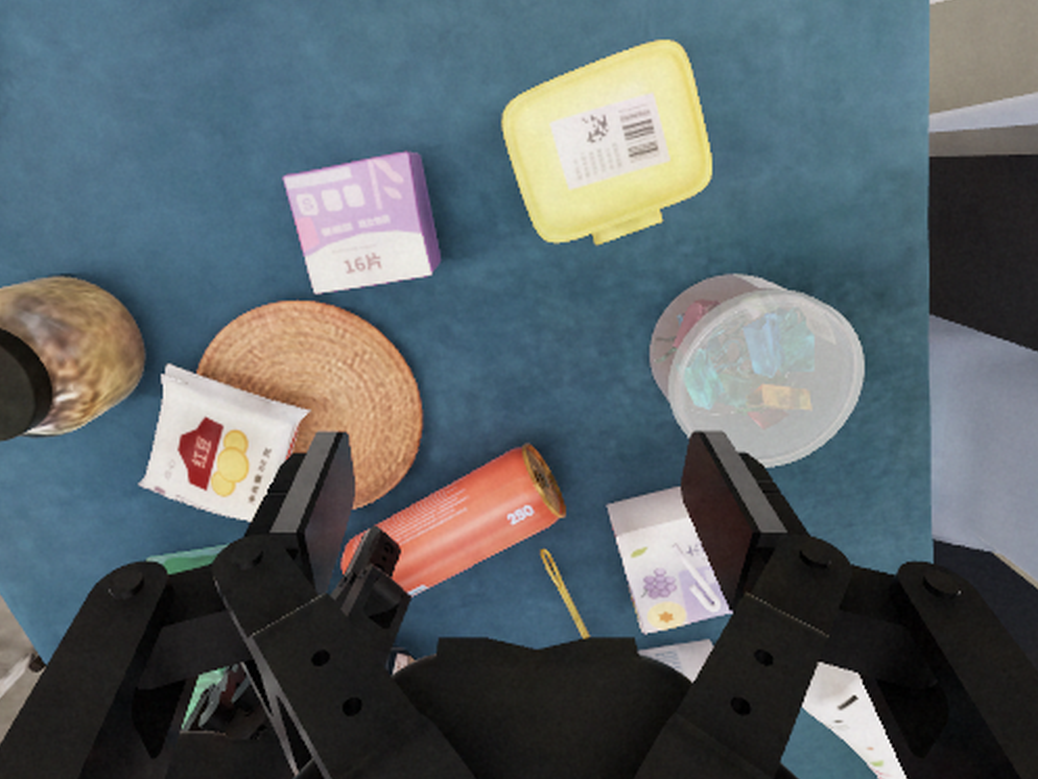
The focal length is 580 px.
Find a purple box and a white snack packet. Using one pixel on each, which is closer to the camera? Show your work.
Purple box: pixel (368, 241), depth ≈ 31.6 cm
White snack packet: pixel (207, 470), depth ≈ 37.3 cm
Comparison: 31.6 < 37.3
Closer: purple box
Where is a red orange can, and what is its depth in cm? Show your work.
Position in the image: (454, 523)
Opposite edges: (450, 484), (488, 557)
Apparent size = √((488 - 450)² + (557 - 484)²) = 82 px
True size ≈ 5.3 cm
Depth = focal length · true size / apparent size = 580 · 5.3 / 82 = 37.5 cm
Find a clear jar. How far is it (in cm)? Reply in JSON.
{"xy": [69, 322], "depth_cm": 32.9}
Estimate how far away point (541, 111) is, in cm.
26.4
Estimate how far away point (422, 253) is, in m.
0.317
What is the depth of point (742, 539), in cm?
11.5
